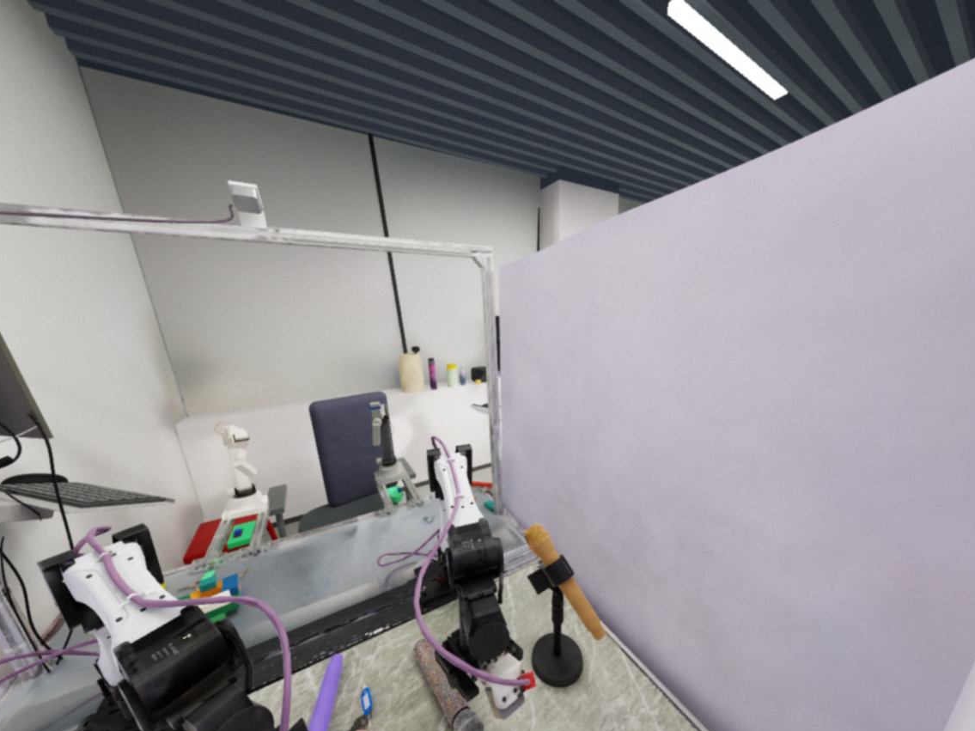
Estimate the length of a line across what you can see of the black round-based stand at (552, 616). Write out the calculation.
Actual size ≈ 25.5 cm
Opposite edges: (547, 566), (559, 687)
Apparent size = sqrt((559 - 547)^2 + (687 - 566)^2) = 122 px
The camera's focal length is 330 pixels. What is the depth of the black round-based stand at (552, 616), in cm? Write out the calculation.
Depth = focal length * actual size / apparent size = 330 * 25.5 / 122 = 69.0 cm
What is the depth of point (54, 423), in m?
1.146
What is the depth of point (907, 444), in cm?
36.5
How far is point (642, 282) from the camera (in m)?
0.635
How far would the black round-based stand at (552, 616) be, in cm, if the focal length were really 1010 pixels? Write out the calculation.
Depth = focal length * actual size / apparent size = 1010 * 25.5 / 122 = 211.1 cm
